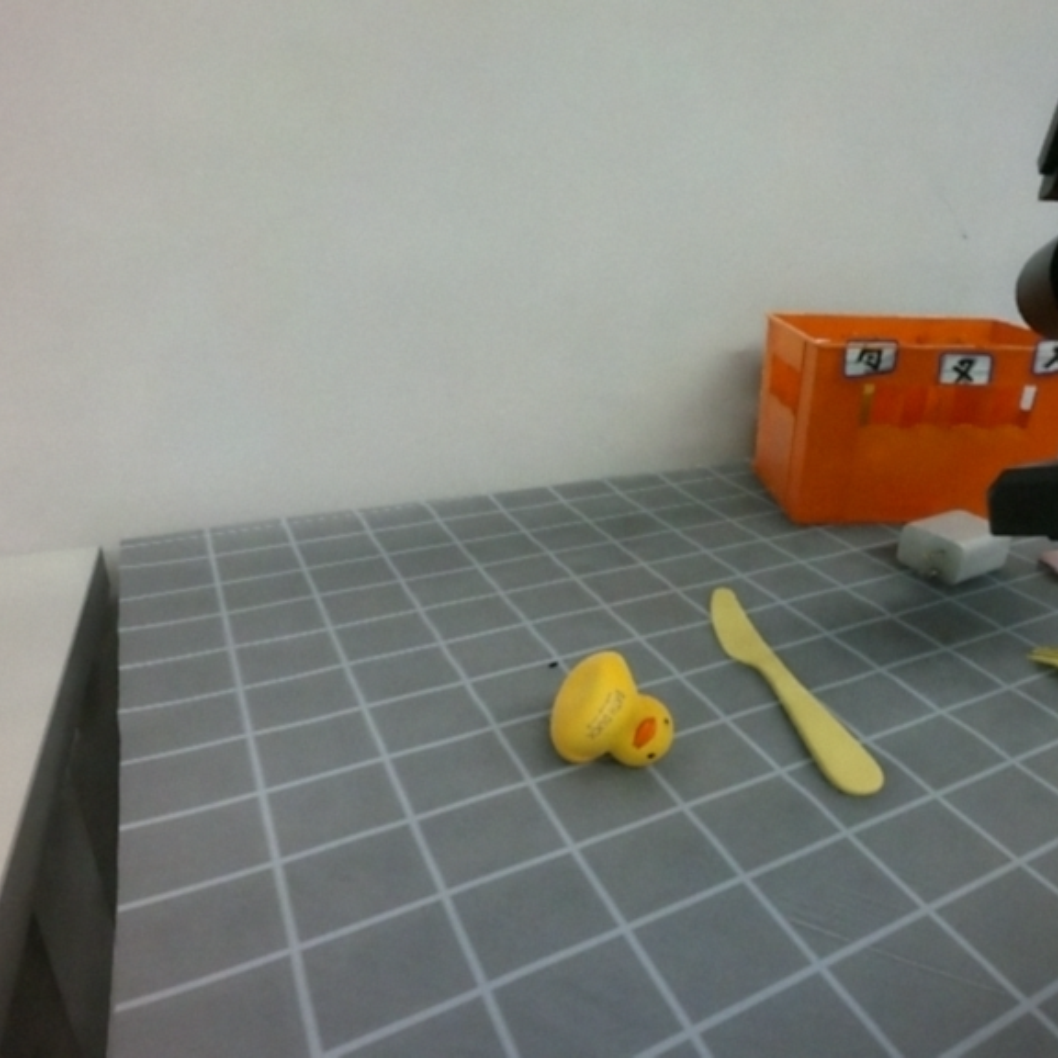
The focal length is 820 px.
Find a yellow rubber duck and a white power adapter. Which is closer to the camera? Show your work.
Yellow rubber duck: at (632, 737), depth ≈ 32.0 cm
White power adapter: at (937, 555), depth ≈ 49.4 cm
Comparison: 32.0 < 49.4
Closer: yellow rubber duck
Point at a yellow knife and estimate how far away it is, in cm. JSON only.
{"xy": [823, 733], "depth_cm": 35.0}
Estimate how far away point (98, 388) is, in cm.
48.8
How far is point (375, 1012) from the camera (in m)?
0.233
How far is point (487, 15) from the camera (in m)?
0.508
